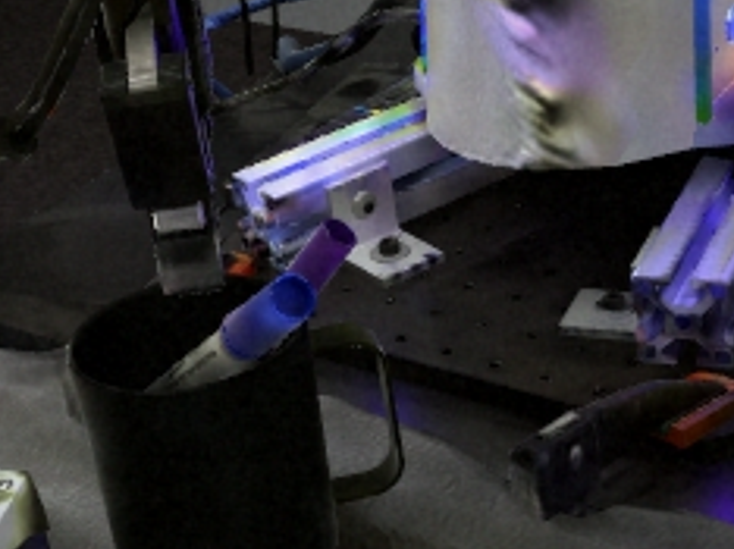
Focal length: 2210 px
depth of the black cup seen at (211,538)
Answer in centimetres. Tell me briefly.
I'd say 74.3 cm.
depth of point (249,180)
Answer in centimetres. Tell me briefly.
I'd say 102.2 cm.
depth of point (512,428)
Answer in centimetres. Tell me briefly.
I'd say 90.3 cm.
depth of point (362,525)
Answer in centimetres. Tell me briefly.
I'd say 83.2 cm.
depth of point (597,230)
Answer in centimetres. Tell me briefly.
I'd say 102.2 cm.
